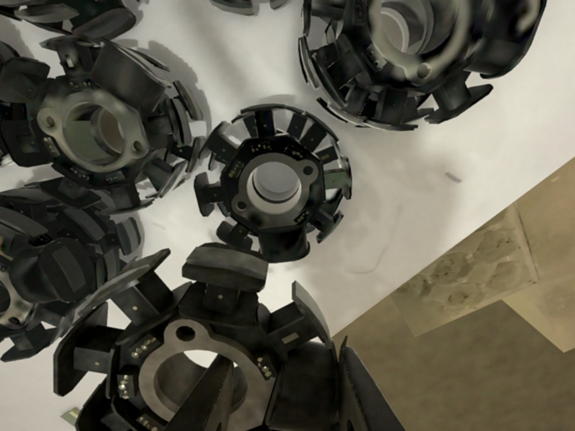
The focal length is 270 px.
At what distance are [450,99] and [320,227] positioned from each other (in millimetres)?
86

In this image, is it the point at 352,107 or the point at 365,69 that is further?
the point at 352,107

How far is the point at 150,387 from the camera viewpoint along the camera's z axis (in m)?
0.087

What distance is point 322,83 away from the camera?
10.9 centimetres

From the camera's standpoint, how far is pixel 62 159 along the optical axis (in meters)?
0.146

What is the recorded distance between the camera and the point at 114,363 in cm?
8.3

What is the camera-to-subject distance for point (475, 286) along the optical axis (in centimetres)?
73.9

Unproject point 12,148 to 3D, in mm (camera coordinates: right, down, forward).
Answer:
(-134, -33, 140)

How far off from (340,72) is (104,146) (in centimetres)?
14.2

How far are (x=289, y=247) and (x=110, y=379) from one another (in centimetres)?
9.3

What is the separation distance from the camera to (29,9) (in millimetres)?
123

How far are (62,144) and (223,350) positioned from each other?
133mm

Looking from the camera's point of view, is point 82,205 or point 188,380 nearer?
point 188,380

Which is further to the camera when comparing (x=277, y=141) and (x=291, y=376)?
(x=277, y=141)

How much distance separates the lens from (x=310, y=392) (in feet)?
0.272

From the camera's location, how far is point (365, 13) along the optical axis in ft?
0.317

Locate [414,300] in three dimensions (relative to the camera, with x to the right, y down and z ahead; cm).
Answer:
(36.6, 24.1, 75.7)
